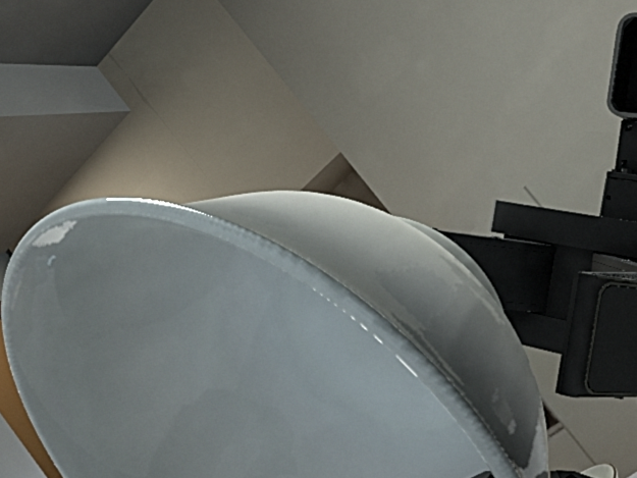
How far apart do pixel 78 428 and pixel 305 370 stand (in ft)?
0.17

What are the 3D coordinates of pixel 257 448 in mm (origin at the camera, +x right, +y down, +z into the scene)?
(-14, 51, 202)

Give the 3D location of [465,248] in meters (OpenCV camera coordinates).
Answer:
(0.052, 0.003, 0.280)

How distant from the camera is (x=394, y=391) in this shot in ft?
0.61

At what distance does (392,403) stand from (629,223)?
0.14m

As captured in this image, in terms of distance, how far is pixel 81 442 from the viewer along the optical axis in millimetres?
187

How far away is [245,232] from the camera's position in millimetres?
113

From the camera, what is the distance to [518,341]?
14.1 cm

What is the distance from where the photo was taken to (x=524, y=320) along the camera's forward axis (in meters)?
0.30

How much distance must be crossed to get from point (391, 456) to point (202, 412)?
46 mm

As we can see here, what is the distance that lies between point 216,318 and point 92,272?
40 mm

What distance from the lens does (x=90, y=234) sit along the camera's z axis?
0.14 meters

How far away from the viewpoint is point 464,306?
0.427 feet

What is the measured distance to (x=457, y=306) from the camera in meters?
0.13

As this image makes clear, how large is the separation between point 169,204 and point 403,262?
3.7cm

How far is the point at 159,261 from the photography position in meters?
0.17

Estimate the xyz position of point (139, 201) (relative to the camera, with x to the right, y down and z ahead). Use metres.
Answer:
(-0.026, -0.006, 0.123)
